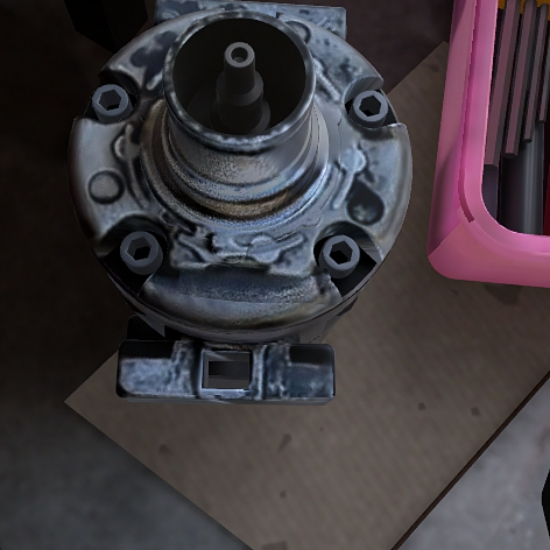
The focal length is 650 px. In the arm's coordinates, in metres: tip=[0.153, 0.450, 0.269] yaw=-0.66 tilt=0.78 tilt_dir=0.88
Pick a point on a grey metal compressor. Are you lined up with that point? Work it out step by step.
Grey metal compressor: pixel (256, 145)
Where the gripper would land if it went straight down: (243, 446)
Offset right in the image ≈ -0.002 m
Offset up in the image ≈ 0.078 m
Image right, in the arm's axes = (cos(yaw), sin(yaw)) = (cos(-0.66), sin(-0.66)) = (0.790, -0.613)
Image up, in the arm's axes = (-sin(yaw), cos(yaw)) = (0.613, 0.790)
Move = offset right * image right + offset up * image up = -0.002 * (0.790, -0.613) + 0.078 * (0.613, 0.790) = (0.046, 0.063) m
New position = tip + move = (0.153, 0.450) + (0.046, 0.063) = (0.199, 0.513) m
Distance to move = sqrt(0.046^2 + 0.063^2) = 0.078 m
Lined up (within 0.02 m)? 0.078 >= 0.02, so no
